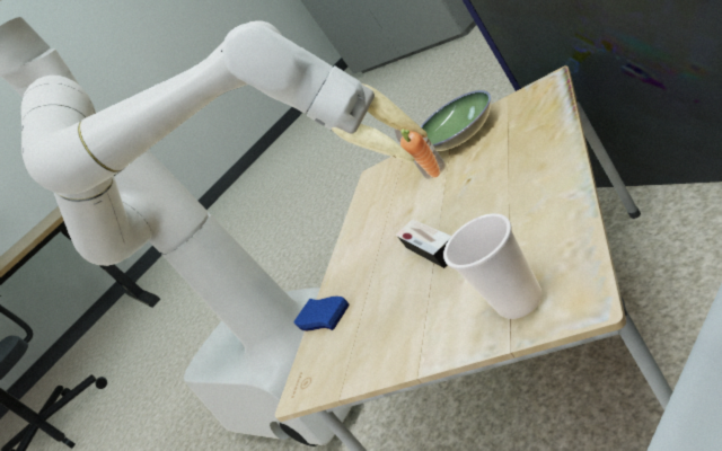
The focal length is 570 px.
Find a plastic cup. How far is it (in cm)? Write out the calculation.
Position in the image: (475, 257)
Edges: (469, 222), (513, 319)
Span in pixels = √((513 - 469)² + (319 - 222)²) = 107 px
Actual span ≈ 15.1 cm
Distance from the camera = focal length × actual span / span in pixels = 570 × 15.1 / 107 = 80.4 cm
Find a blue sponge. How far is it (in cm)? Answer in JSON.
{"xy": [329, 308], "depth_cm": 110.4}
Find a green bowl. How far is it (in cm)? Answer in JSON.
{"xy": [449, 127], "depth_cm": 143.1}
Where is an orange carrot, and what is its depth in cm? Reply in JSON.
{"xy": [430, 165], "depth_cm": 90.6}
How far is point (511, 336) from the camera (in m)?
0.787
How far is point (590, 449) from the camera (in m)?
1.087
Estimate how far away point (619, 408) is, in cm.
111.2
